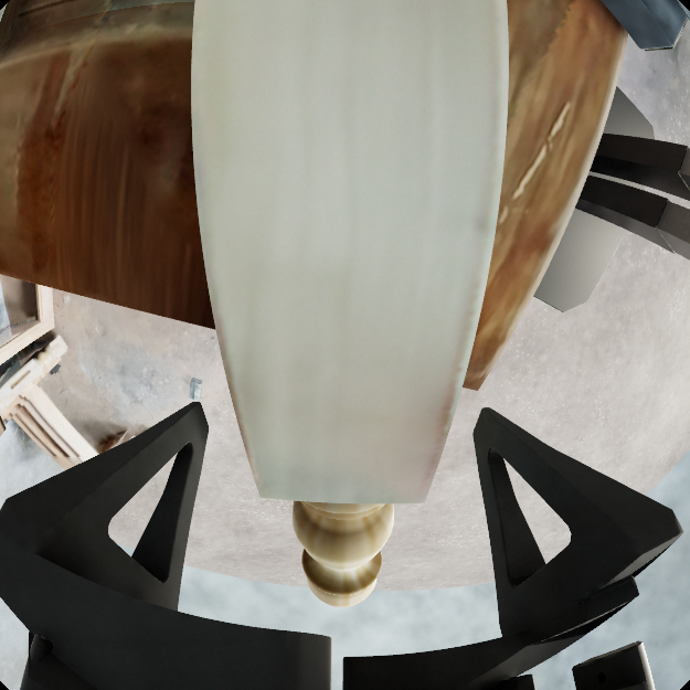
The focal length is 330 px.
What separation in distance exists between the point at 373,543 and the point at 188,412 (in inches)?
4.90

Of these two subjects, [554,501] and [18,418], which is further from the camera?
[18,418]

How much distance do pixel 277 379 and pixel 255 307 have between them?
0.070ft

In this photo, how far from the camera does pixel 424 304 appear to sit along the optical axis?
75 millimetres

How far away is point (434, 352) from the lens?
0.268 ft

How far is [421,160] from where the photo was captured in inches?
2.28

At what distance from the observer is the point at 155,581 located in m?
0.066

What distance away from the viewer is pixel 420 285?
72 millimetres

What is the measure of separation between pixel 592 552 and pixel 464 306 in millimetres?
64

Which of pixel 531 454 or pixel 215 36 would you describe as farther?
pixel 531 454

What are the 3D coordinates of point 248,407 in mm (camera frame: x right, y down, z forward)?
(-28, 18, 93)

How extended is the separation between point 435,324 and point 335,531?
0.423ft

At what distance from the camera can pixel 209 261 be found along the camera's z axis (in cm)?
7.0

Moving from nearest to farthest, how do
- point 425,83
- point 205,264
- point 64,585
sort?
point 64,585 → point 425,83 → point 205,264

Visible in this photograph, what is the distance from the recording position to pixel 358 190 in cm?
6.2

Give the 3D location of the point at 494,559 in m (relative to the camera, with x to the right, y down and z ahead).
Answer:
(0.050, 0.071, 0.086)

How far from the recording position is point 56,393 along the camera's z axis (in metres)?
1.104
